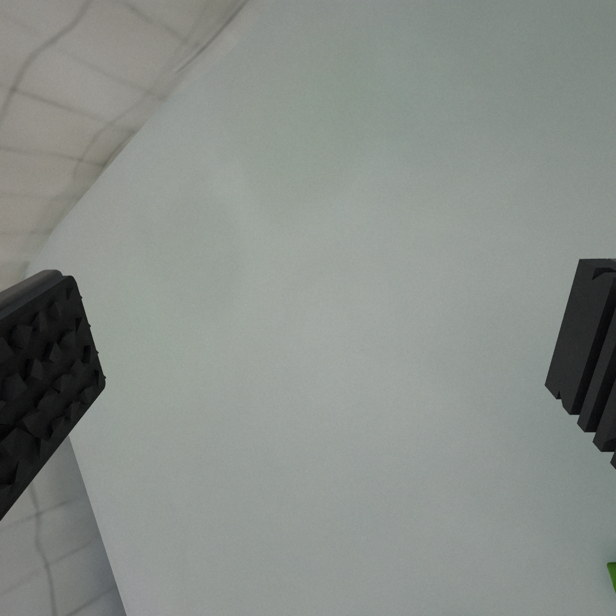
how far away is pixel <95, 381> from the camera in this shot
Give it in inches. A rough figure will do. Estimated at 3 in.
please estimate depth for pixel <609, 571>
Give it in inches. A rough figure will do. I'd estimate 6 in.
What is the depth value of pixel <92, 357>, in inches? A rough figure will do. Maybe 3 in.
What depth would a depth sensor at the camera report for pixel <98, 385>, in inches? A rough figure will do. 3 in from the camera.
